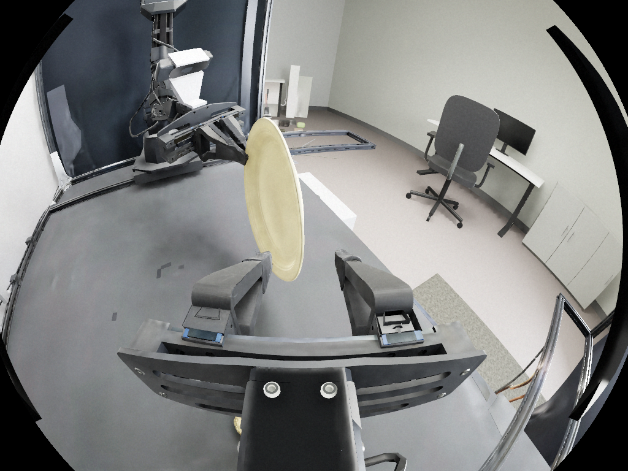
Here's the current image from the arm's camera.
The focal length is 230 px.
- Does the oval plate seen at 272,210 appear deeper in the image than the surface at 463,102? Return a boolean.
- False
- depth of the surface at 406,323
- Around 0.090 metres.
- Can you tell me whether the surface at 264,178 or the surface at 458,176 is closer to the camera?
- The surface at 264,178.
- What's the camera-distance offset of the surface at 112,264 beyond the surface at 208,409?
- Around 0.213 metres.
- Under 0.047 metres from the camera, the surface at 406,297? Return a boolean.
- False
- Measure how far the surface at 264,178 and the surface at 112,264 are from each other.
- Around 0.315 metres.
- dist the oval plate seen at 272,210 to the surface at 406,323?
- Around 0.211 metres.
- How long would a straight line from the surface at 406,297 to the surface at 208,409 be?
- Around 0.109 metres.
